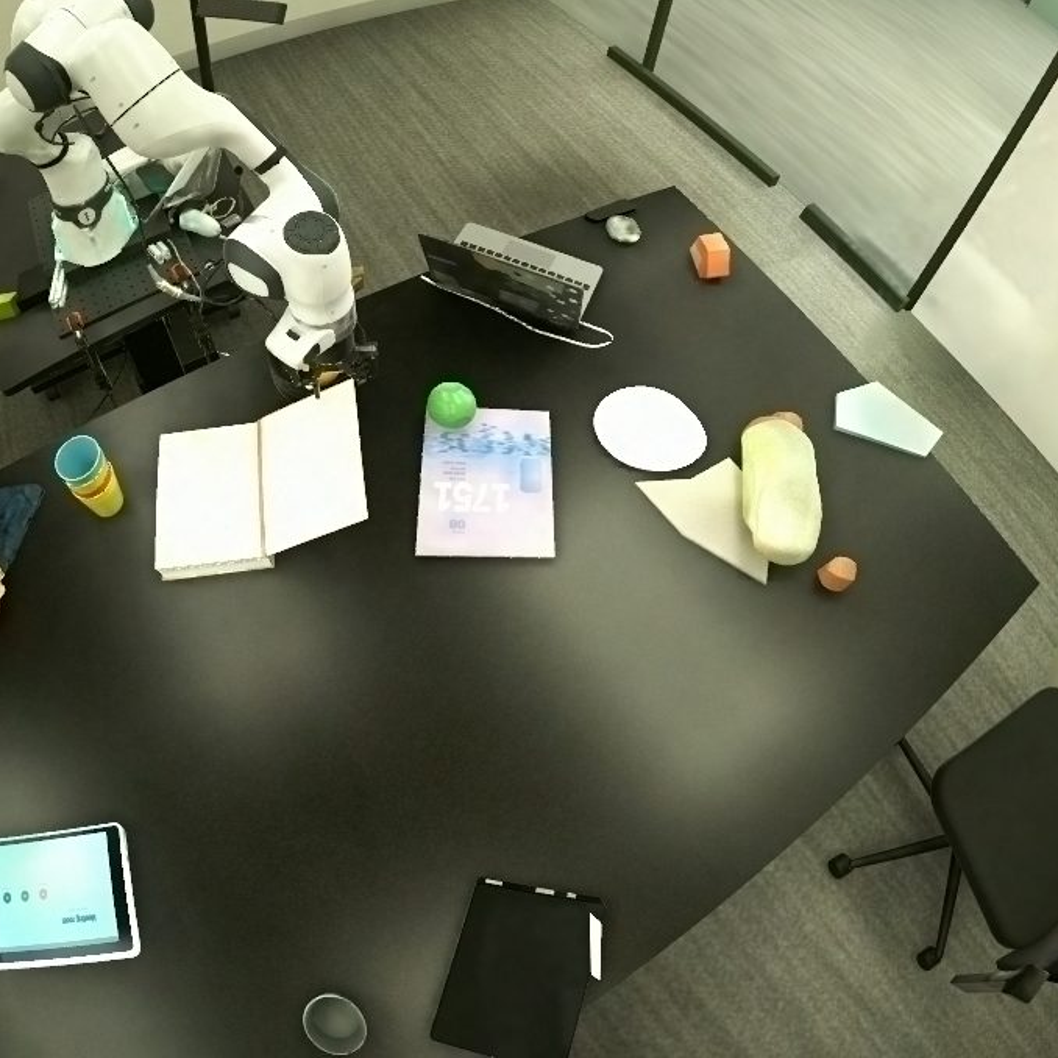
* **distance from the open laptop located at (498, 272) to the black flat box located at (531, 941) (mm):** 1038
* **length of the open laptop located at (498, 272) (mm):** 311
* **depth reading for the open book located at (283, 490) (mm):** 1088
